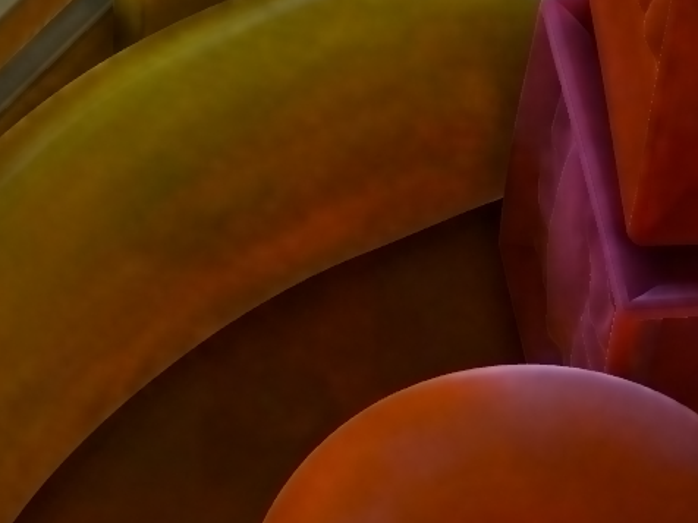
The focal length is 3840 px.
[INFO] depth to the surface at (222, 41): 53 cm
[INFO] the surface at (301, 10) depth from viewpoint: 54 cm
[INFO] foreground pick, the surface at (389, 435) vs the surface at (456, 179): the surface at (389, 435)
